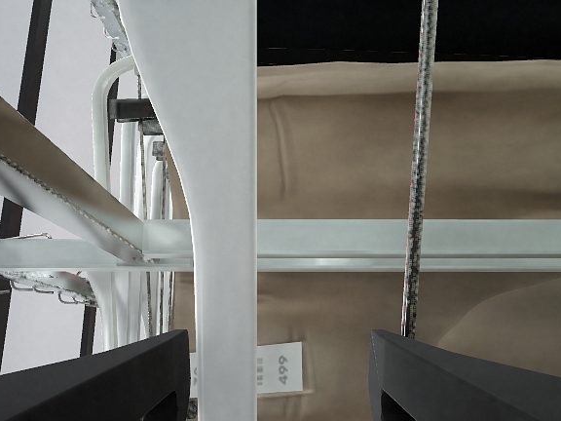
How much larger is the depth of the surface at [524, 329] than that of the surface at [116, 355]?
Roughly 40.6 centimetres farther from the camera.

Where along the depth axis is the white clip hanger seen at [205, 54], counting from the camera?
It's roughly 9.9 centimetres from the lens.

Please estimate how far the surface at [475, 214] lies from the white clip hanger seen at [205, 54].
Somewhere around 43.2 centimetres.

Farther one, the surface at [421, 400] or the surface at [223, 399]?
The surface at [223, 399].

